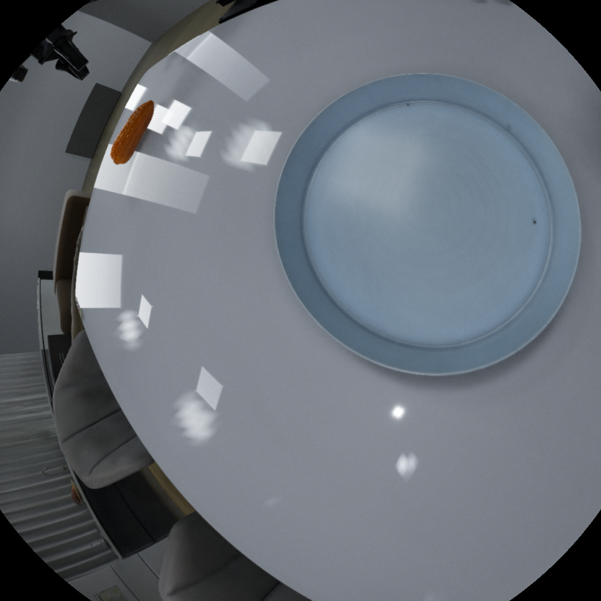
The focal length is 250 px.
Q1. Please compute the straight-line distance between the spot at (367, 325) and the orange corn at (142, 112). No need to be exact. Answer in a sentence.
A1. Going straight from the spot at (367, 325) to the orange corn at (142, 112) covers 49 cm.

Q2. Please give distance of the spot at (535, 228) from the light blue plate at (438, 247). No need to be exact. Answer in a sentence.
A2. The light blue plate at (438, 247) lies at a distance from the spot at (535, 228) of about 6 cm.

Q3. How far from the camera would you say the spot at (397, 307) is? No need to be exact. Use a full sentence.
A3. The camera's distance to the spot at (397, 307) comes out to 13 cm.

Q4. Looking at this photo, would you say the orange corn at (142, 112) is nearer to the camera than the light blue plate at (438, 247)?
A4. no

Q5. What's the depth of the spot at (474, 334) in this frame? No need to be exact. Use a full sentence.
A5. The camera's distance to the spot at (474, 334) comes out to 11 cm.

Q6. Tell me the distance between the spot at (183, 532) and the spot at (569, 211). No need to be exact. Answer in a sentence.
A6. The Euclidean distance from the spot at (183, 532) to the spot at (569, 211) measures 69 cm.

Q7. Which one is less deep in the scene, the spot at (535, 228) or the spot at (183, 532)? Answer in a sentence.
A7. Out of the spot at (535, 228) and the spot at (183, 532), closest to the camera is the spot at (535, 228).

Q8. Distance of the spot at (367, 325) from the lens? No need to be exact. Tell me briefly.
A8. The spot at (367, 325) is at a depth of 14 cm.

